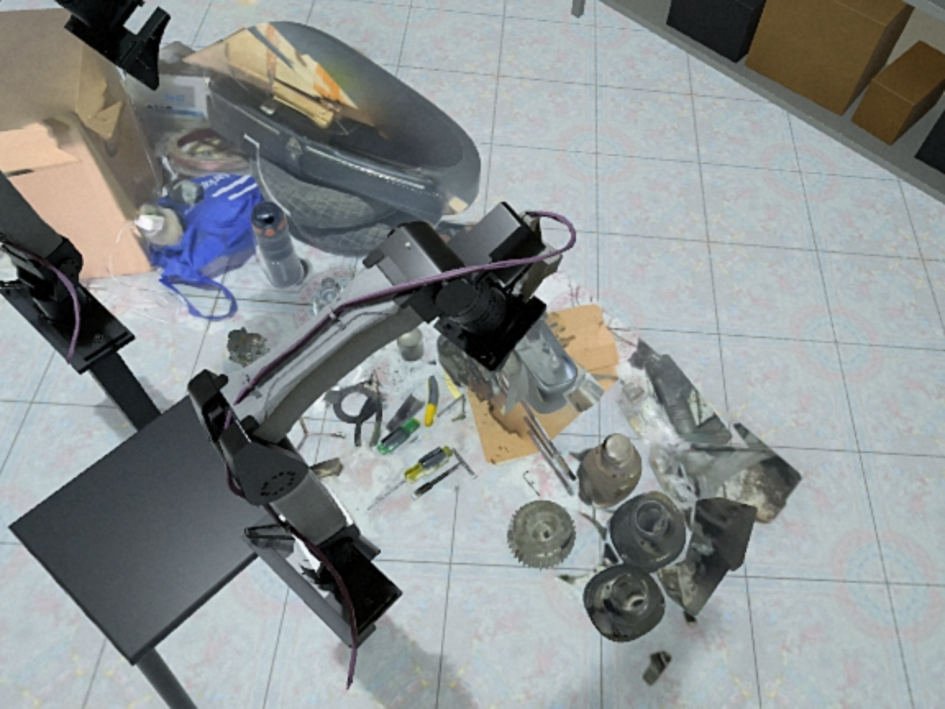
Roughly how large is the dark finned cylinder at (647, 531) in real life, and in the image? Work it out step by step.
Real size ~ 14.3 cm
Opposite edges: (631, 499), (664, 565)
Apparent size = sqrt((664 - 631)**2 + (565 - 499)**2) = 74 px
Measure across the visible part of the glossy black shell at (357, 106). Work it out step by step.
Real size ~ 29.9 cm
Opposite edges: (313, 173), (383, 69)
Apparent size = sqrt((383 - 313)**2 + (173 - 69)**2) = 125 px
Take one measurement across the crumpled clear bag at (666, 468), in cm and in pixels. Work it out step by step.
Real size ~ 14.7 cm
Opposite edges: (654, 443), (685, 505)
Apparent size = sqrt((685 - 654)**2 + (505 - 443)**2) = 69 px
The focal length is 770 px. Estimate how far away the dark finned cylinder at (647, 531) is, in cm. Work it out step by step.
Depth = focal length * real size / apparent size = 770 * 14.3 / 74 = 148.8 cm
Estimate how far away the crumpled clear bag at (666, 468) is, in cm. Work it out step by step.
Depth = focal length * real size / apparent size = 770 * 14.7 / 69 = 164.0 cm
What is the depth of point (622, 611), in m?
1.378
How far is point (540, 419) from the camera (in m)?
1.677
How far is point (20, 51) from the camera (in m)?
1.505
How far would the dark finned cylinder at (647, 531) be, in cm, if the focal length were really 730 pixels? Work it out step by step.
Depth = focal length * real size / apparent size = 730 * 14.3 / 74 = 141.1 cm
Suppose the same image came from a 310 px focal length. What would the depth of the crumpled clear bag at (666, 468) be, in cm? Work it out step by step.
Depth = focal length * real size / apparent size = 310 * 14.7 / 69 = 66.0 cm
